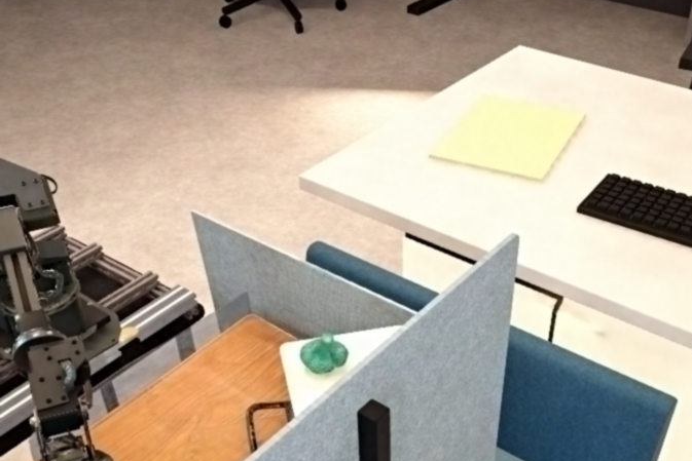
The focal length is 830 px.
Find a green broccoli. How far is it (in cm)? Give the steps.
Location: (326, 352)
Edge pixels: (304, 365), (343, 344)
Size in the image = sqrt((343 - 304)**2 + (365 - 344)**2) = 44 px
Actual size ~ 5.1 cm
Distance from the camera = focal length * actual size / size in the image = 830 * 5.1 / 44 = 96.2 cm
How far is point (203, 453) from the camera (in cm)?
100.6
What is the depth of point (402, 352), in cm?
73.5
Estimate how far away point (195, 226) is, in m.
1.204
